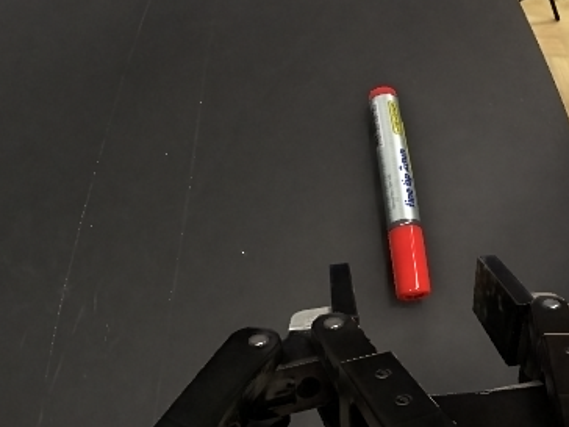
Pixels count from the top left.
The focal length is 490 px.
**Question:** What depth would a depth sensor at the camera report for the point at [75, 421]?
(A) 2.6 inches
(B) 4.8 inches
(C) 9.1 inches
**Answer:** (C)

**Question:** Which of the point at [75, 276] and the point at [252, 380] is the camera farther from?
(A) the point at [75, 276]
(B) the point at [252, 380]
**Answer:** (A)

**Question:** Give me the depth of the point at [363, 354].
(A) 4.2 inches
(B) 2.7 inches
**Answer:** (A)

**Question:** Distance between the point at [75, 276] and the point at [252, 380] please
(A) 7.9 inches
(B) 5.3 inches
**Answer:** (A)

**Question:** Report the depth value at the point at [149, 413].
(A) 5.2 inches
(B) 9.1 inches
**Answer:** (B)

**Question:** The point at [75, 421] and the point at [466, 66]: distance?
(A) 12.9 inches
(B) 6.6 inches
(C) 25.2 inches
(D) 3.4 inches
**Answer:** (A)

